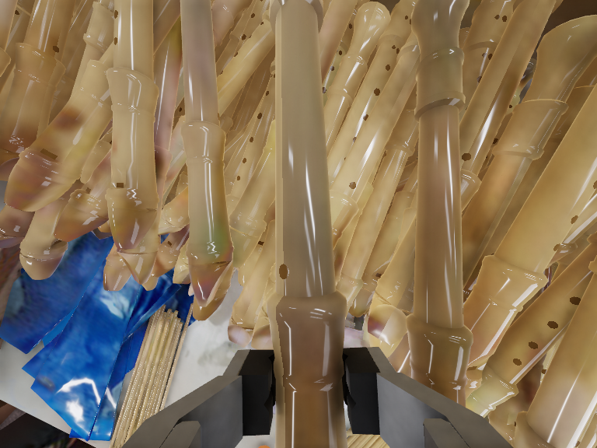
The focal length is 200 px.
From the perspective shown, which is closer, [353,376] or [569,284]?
[353,376]

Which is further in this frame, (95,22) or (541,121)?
(95,22)

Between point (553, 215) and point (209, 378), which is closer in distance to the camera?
point (553, 215)

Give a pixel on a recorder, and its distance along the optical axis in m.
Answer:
(298, 232), 0.069 m

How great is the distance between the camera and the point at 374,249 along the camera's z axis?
191mm

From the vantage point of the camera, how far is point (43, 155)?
15.2 cm

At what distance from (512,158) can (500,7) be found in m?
0.10

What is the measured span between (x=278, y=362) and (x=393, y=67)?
21.6 centimetres

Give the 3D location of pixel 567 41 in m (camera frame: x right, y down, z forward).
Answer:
(0.153, -0.104, 0.114)

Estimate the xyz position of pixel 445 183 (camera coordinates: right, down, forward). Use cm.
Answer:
(7.8, -2.1, 10.7)

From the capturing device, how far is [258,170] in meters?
0.16

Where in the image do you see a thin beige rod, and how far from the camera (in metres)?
[151,402], 0.351 metres

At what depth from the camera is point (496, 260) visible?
13.0cm

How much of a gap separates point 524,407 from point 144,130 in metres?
0.39

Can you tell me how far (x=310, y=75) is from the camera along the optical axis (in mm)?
79

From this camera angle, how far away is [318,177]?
73 millimetres

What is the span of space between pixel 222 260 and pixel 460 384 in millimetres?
148

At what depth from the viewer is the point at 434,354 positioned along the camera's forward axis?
0.10 meters

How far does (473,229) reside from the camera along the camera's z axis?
0.15 metres
